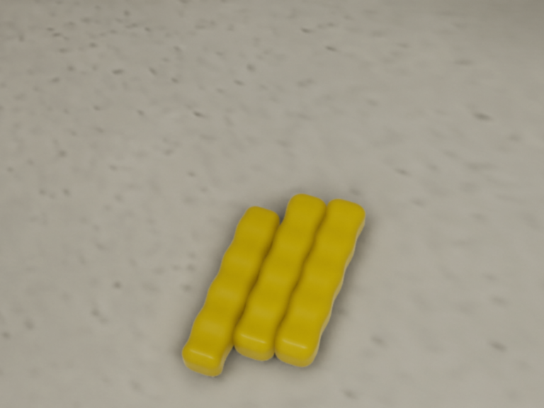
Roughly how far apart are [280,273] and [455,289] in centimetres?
5.3

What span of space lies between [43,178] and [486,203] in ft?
0.461

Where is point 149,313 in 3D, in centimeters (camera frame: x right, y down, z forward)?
(-3.6, 3.2, 27.1)

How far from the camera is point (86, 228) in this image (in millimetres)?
287

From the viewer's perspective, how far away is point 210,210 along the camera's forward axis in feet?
0.949

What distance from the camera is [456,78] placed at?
0.314m

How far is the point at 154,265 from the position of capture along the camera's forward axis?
0.280 metres

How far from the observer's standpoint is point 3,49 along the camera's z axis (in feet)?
1.072

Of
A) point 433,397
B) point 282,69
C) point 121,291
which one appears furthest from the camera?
point 282,69

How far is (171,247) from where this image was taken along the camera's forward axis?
0.283 metres

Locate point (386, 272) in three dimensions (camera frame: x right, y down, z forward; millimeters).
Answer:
(34, 20, 276)

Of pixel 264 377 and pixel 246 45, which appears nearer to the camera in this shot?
pixel 264 377

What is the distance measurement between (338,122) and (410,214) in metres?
0.042

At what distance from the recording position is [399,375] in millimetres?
259

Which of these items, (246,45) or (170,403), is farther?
(246,45)

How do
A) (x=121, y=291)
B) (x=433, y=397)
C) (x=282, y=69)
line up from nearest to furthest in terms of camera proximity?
1. (x=433, y=397)
2. (x=121, y=291)
3. (x=282, y=69)

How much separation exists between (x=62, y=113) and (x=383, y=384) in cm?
14.0

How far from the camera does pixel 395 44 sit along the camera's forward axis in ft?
1.060

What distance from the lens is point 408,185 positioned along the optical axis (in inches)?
11.50

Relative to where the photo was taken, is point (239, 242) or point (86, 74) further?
point (86, 74)

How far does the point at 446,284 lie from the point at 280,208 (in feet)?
0.185

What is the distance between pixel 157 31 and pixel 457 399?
16.5cm

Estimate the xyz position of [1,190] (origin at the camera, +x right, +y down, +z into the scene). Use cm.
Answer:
(-8.6, -0.4, 29.5)
